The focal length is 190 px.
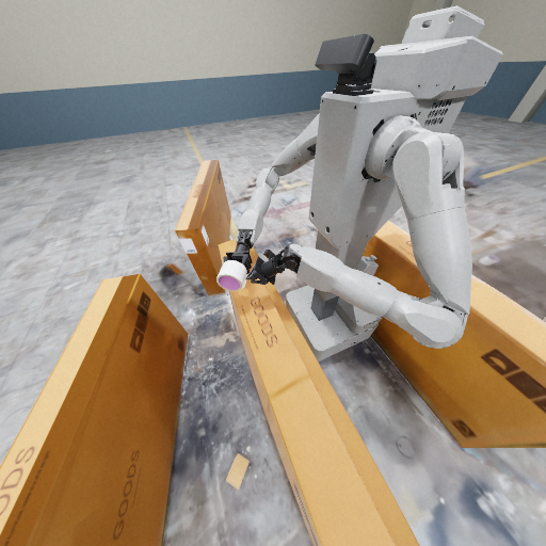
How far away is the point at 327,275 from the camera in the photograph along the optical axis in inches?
22.15

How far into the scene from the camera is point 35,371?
4.669 ft

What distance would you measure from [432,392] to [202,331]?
5.209 feet

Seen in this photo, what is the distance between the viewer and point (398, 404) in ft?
3.937

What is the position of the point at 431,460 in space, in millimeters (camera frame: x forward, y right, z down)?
(1031, 842, 995)

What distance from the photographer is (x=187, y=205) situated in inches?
59.61

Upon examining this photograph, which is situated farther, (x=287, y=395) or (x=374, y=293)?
(x=287, y=395)

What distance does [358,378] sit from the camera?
1.309 m

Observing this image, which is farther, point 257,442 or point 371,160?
point 257,442

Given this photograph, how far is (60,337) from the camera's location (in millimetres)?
1600

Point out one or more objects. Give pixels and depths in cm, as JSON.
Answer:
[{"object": "small orange cardboard scrap", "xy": [238, 478], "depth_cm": 100.7}, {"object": "long orange cardboard box", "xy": [294, 394], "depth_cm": 60.1}, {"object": "tape", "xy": [231, 269], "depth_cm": 72.3}]

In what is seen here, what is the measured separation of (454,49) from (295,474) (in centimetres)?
108.6

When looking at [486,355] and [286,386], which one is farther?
[486,355]

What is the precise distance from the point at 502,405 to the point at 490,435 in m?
0.215

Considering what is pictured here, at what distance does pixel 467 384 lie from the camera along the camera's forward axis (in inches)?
36.15

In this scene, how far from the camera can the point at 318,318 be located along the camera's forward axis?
133.7 centimetres

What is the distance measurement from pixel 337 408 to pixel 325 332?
700mm

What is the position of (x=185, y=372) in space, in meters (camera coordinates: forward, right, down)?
(1.376, -0.625, 0.708)
